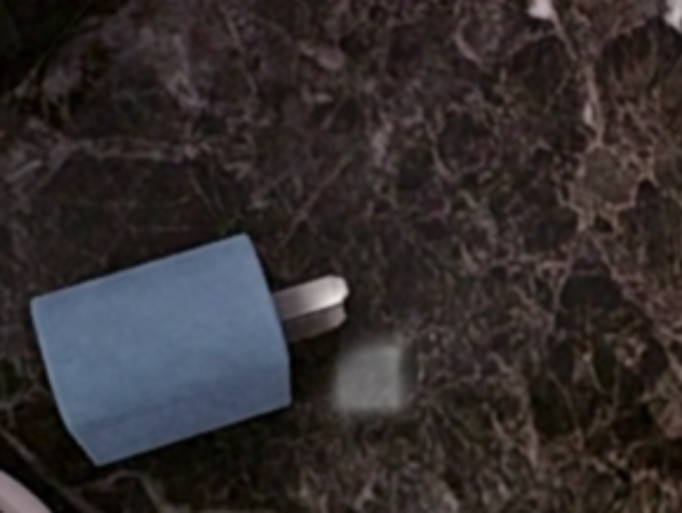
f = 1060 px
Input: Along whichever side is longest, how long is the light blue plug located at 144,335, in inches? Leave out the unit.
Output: 2.3
